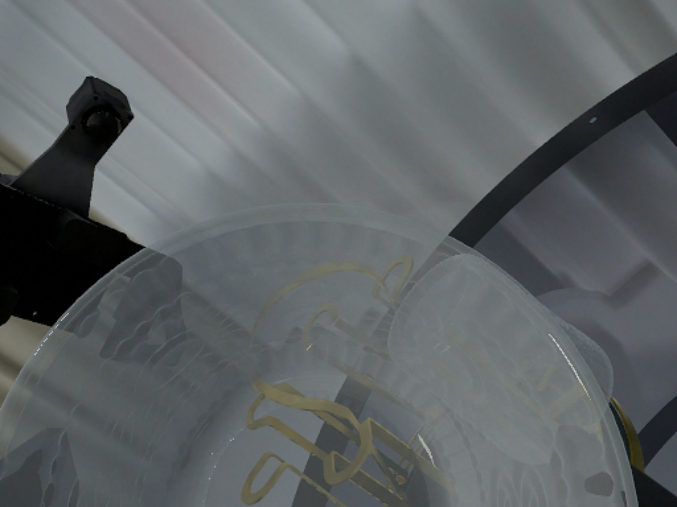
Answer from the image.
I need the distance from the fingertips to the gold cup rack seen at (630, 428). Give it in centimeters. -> The gold cup rack is 36.0 cm away.
